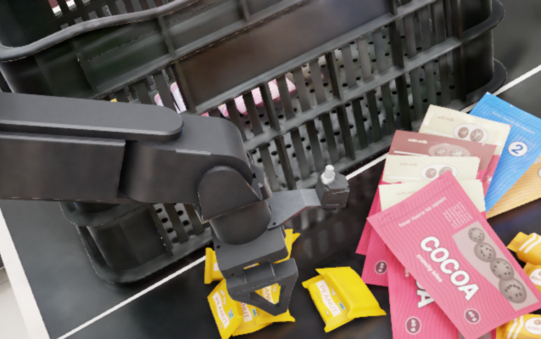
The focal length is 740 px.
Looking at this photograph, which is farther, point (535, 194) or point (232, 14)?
point (535, 194)

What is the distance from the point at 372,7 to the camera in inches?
31.98

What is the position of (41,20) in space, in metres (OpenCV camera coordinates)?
(-0.310, -0.202, 1.008)

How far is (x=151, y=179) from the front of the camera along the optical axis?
0.622 meters

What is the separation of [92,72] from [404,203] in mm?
333

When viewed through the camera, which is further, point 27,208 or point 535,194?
point 27,208

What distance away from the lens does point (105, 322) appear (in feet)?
2.717

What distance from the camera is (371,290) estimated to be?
776 millimetres

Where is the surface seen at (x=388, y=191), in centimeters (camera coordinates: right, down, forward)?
(12.3, 2.3, 77.5)

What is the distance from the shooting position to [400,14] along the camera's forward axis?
2.695 feet

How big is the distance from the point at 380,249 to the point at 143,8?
0.514 m

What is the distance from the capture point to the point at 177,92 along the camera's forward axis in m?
1.082

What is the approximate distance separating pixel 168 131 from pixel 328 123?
0.309 metres

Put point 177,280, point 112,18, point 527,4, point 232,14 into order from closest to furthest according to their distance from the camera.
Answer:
point 112,18, point 232,14, point 177,280, point 527,4

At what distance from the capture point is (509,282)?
2.314 ft

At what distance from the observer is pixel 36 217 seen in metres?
0.994

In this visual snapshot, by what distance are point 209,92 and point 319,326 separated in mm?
267
